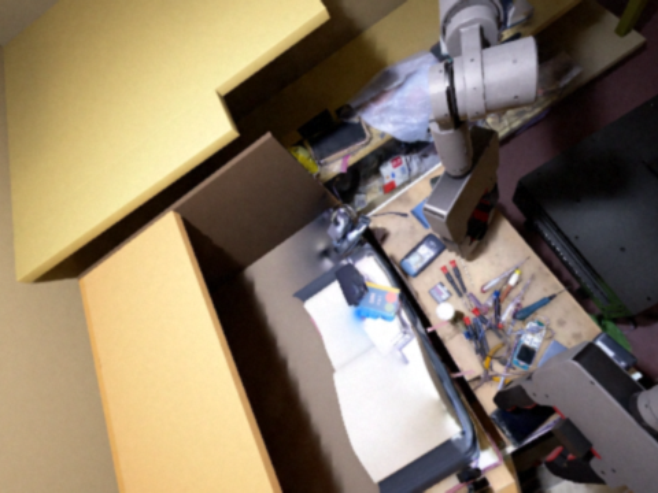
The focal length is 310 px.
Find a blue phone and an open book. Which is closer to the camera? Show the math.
Blue phone: at (413, 266), depth ≈ 77.7 cm
Open book: at (413, 447), depth ≈ 52.2 cm
Comparison: 52.2 < 77.7
Closer: open book
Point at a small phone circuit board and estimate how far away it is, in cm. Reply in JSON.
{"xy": [529, 349], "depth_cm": 66.5}
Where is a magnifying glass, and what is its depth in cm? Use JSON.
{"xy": [492, 347], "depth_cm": 67.7}
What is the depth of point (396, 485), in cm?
53.4
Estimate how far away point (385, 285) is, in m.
0.621
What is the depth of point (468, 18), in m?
0.342
